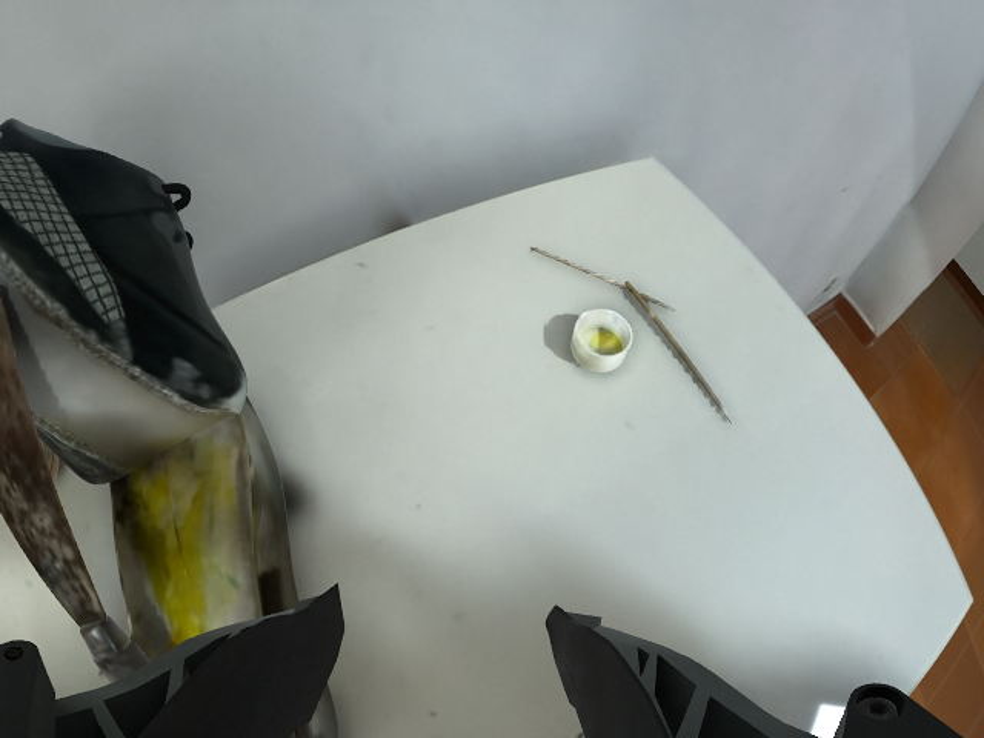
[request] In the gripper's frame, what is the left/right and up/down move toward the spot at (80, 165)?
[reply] 15.5 centimetres left / 13.8 centimetres up
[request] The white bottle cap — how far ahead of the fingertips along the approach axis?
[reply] roughly 15.9 centimetres
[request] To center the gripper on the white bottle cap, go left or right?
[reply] right
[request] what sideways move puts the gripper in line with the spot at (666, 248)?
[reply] 12.6 centimetres right
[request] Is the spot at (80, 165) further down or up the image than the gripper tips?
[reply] up
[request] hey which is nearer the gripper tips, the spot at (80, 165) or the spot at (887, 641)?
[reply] the spot at (80, 165)
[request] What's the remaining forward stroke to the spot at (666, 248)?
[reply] roughly 19.6 centimetres
